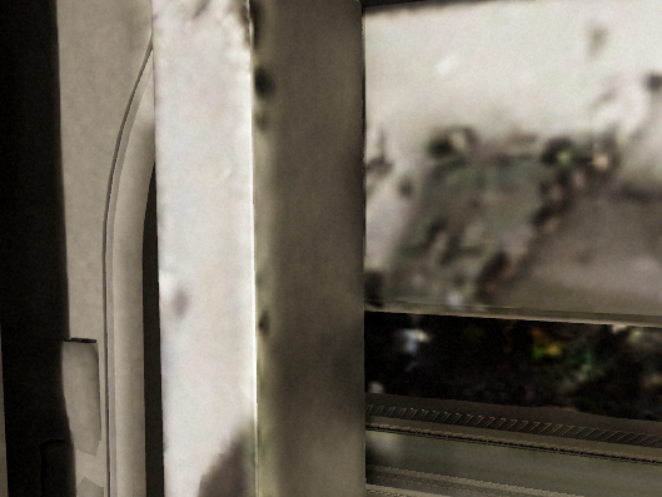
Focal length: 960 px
(1) Distance of pixel x=202, y=28 relative to pixel x=471, y=6 (mm)?
Solution: around 39 mm
(2) Who's farther from the camera here, pixel x=202, y=28 or pixel x=406, y=247?
Solution: pixel x=406, y=247
(3) Tell me how far into the scene pixel x=548, y=139 sits, measured from the camera. (Unit: mm)
Solution: around 129 mm
